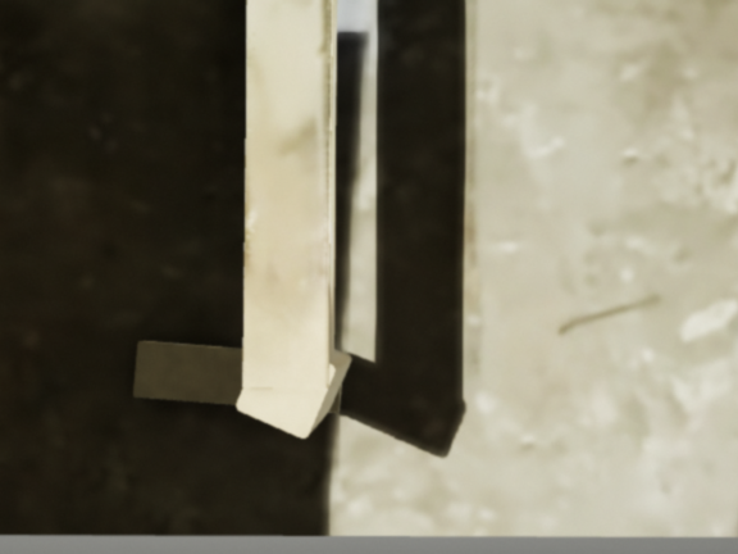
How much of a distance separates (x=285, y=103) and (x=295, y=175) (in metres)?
0.03

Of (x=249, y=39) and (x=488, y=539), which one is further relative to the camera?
(x=249, y=39)

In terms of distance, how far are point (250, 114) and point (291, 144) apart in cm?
2.3

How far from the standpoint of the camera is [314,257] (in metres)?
0.49

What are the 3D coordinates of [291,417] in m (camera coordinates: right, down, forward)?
(-0.035, 0.063, 0.492)

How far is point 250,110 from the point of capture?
1.626 ft

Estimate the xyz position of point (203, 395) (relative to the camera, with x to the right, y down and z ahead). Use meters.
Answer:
(-0.100, 0.072, 0.657)

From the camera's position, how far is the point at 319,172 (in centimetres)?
49.4

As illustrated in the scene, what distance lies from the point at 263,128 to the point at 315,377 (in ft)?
0.38

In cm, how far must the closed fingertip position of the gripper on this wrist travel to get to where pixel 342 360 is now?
46.5

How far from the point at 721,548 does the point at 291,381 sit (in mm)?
473

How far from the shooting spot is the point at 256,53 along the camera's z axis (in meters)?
0.50

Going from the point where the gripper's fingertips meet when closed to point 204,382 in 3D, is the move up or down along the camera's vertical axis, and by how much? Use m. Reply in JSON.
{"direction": "down", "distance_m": 0.046}

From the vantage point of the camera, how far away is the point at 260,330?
0.49 metres

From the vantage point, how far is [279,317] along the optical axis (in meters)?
0.49

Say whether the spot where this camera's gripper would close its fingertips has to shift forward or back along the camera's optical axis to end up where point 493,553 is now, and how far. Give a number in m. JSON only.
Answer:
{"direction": "back", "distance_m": 0.080}

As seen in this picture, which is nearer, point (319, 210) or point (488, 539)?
point (488, 539)

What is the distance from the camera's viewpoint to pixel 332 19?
0.50 m

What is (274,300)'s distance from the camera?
1.615 feet

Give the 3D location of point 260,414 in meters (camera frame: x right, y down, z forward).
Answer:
(-0.049, 0.062, 0.492)

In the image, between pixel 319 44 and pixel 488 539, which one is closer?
pixel 488 539

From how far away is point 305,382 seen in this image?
49.1 centimetres

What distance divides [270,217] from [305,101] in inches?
2.16

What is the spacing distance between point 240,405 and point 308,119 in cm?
13.3

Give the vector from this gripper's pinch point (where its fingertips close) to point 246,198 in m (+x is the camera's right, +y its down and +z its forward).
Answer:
(-0.056, -0.054, 0.394)
